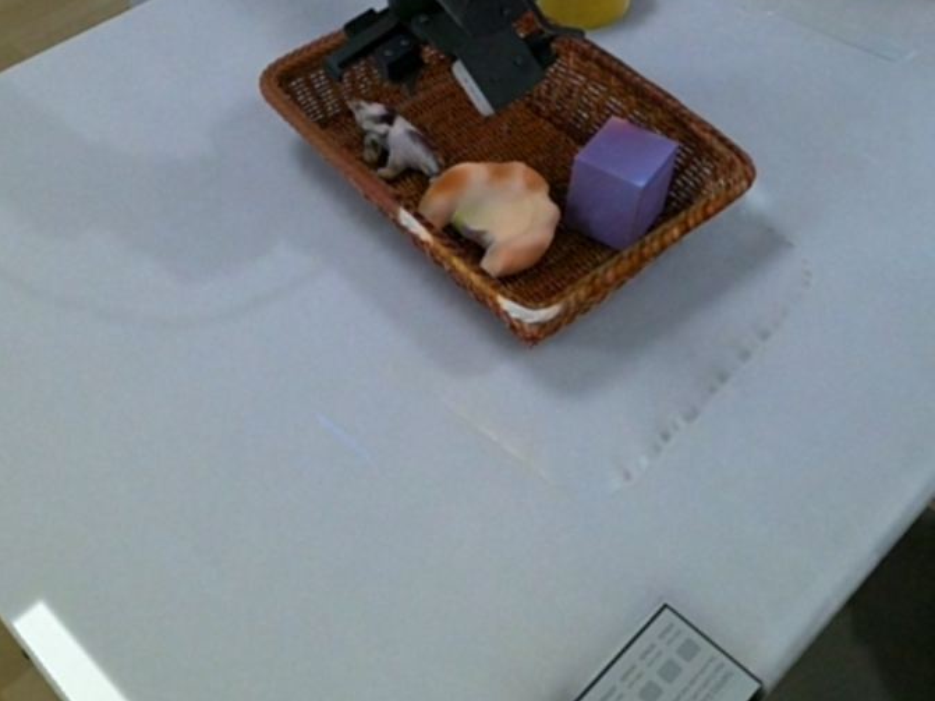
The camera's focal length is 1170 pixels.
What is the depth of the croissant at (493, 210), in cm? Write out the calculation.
Actual size ≈ 7.0 cm
Edges: (469, 239), (531, 168)
Size in the image = √((531 - 469)² + (239 - 168)²) = 94 px
Depth = focal length · actual size / size in the image = 1170 · 7.0 / 94 = 87.1 cm
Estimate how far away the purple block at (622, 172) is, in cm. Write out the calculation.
Actual size ≈ 9.1 cm
Edges: (595, 239), (642, 127)
Size in the image = √((642 - 595)² + (239 - 127)²) = 121 px
Depth = focal length · actual size / size in the image = 1170 · 9.1 / 121 = 88.0 cm
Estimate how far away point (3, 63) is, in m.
2.281
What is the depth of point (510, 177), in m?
0.866
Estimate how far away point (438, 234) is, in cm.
81.4
